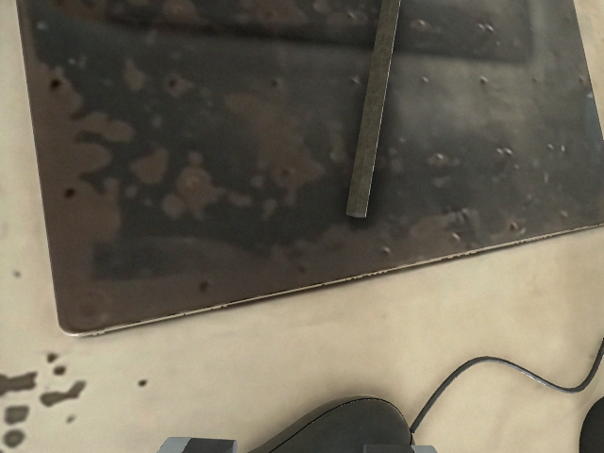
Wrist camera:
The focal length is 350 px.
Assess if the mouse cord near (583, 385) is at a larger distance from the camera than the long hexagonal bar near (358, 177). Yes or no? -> yes
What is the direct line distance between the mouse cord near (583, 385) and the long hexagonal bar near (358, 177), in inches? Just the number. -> 7.3
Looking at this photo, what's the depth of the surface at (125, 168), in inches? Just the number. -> 5.4
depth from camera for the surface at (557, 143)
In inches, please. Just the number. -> 8.5
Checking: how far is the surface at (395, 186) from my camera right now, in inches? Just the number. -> 6.9
